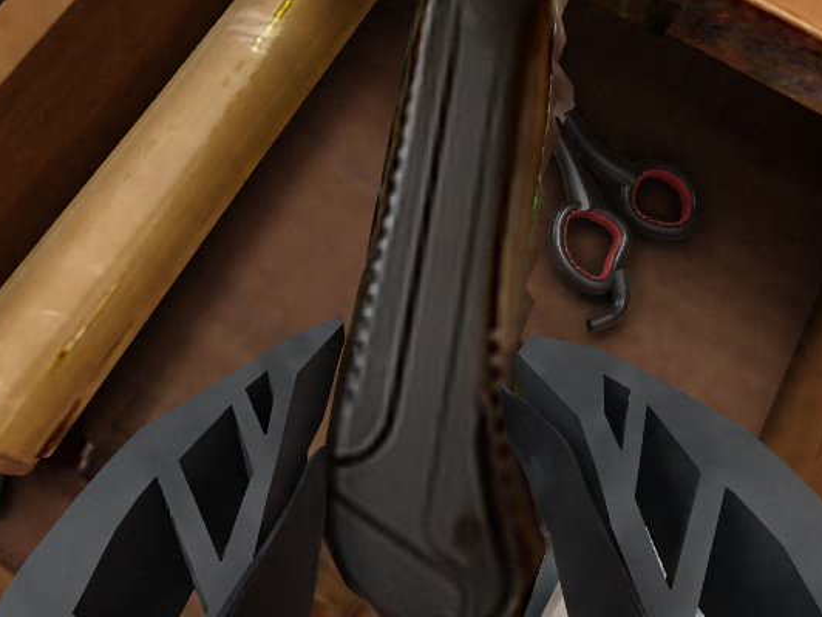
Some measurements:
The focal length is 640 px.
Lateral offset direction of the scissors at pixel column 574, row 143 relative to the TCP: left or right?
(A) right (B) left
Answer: A
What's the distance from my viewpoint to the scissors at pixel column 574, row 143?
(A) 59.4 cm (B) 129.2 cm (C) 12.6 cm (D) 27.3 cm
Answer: D
